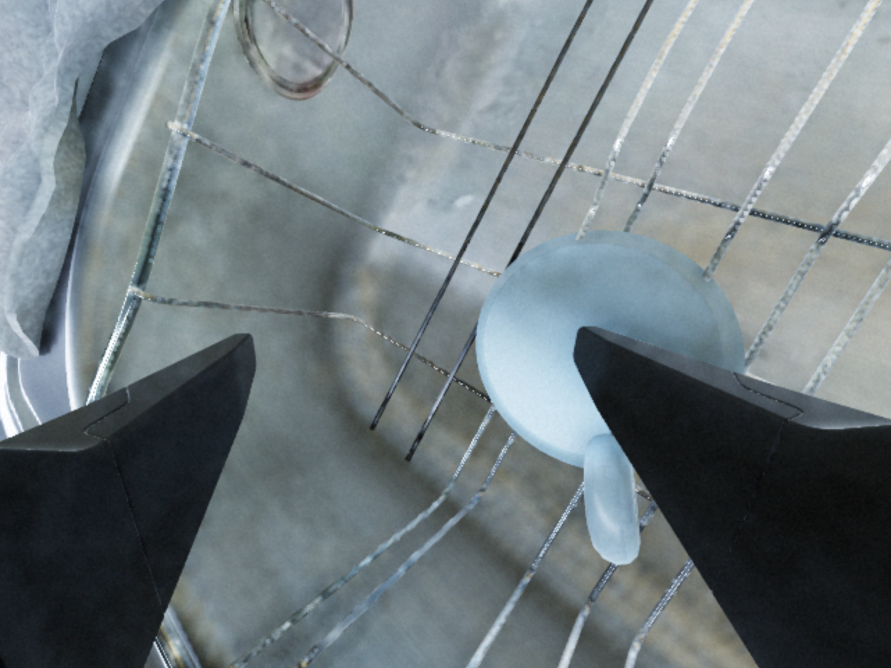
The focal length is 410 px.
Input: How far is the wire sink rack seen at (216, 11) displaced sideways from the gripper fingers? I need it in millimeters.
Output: 59 millimeters left.
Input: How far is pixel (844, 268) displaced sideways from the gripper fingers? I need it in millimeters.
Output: 205 millimeters right.
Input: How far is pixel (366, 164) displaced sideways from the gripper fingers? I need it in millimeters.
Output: 15 millimeters left.
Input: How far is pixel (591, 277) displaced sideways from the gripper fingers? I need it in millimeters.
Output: 61 millimeters right.
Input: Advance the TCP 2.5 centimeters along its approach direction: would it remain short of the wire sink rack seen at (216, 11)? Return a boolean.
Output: True
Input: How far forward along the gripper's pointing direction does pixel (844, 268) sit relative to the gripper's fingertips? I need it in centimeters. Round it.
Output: 7 centimeters.
